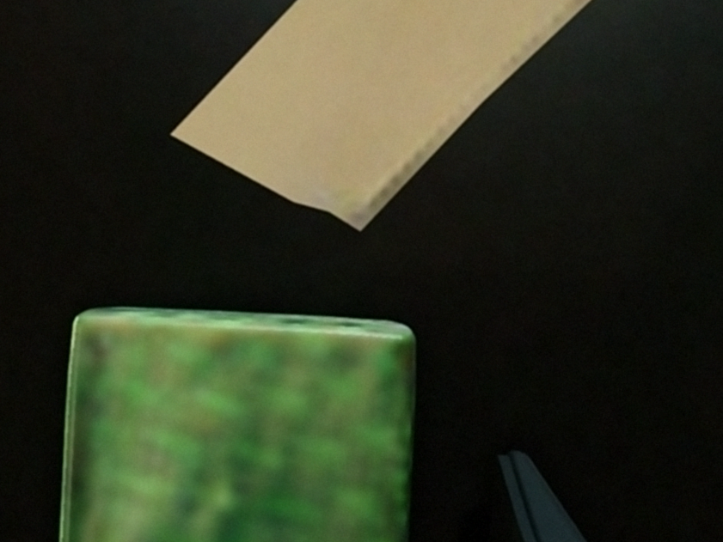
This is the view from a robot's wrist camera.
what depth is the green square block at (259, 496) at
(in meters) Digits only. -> 0.100
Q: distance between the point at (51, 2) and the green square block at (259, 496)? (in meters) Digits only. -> 0.062
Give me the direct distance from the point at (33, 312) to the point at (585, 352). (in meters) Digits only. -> 0.060
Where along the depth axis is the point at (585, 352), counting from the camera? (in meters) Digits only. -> 0.132
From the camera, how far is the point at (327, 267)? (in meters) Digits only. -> 0.131
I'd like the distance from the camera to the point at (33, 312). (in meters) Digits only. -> 0.129
